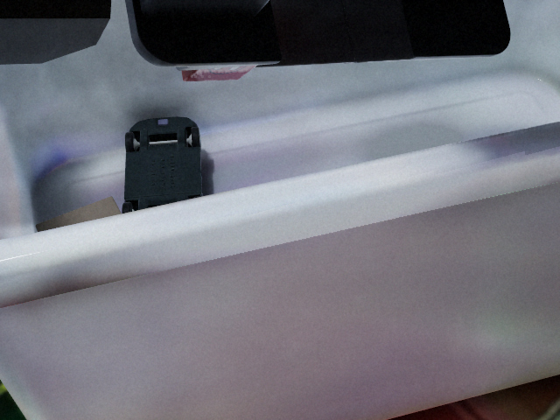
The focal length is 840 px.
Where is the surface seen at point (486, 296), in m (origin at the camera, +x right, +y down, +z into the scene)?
(0.051, 0.021, 0.208)

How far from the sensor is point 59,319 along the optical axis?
0.546 ft

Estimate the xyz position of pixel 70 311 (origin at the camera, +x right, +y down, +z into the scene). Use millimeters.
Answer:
(-41, 20, 165)

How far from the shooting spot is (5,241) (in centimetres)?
14.4

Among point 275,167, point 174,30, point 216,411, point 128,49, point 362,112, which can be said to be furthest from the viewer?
point 362,112

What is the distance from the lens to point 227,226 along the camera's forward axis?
148 millimetres

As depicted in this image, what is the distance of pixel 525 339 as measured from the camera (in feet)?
0.771

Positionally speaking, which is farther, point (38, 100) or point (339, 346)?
point (38, 100)

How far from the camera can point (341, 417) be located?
244mm

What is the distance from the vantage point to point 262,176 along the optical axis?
325 millimetres

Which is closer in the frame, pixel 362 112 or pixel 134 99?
pixel 134 99

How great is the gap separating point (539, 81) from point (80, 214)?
204 mm

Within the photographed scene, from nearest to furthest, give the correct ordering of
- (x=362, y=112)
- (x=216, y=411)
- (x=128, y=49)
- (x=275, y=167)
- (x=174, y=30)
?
(x=174, y=30)
(x=216, y=411)
(x=128, y=49)
(x=275, y=167)
(x=362, y=112)

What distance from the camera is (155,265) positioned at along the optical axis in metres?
0.149

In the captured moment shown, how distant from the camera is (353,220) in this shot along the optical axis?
0.509ft

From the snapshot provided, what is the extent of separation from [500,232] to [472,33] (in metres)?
0.045

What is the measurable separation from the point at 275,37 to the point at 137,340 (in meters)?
0.071

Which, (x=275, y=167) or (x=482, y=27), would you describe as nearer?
(x=482, y=27)

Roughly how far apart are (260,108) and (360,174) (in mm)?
194

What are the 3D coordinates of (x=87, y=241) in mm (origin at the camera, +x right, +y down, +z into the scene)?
(-33, 5, 144)

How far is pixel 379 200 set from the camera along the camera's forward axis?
0.153 m

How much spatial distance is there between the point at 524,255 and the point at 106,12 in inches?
4.54

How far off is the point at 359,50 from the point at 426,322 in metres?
0.070
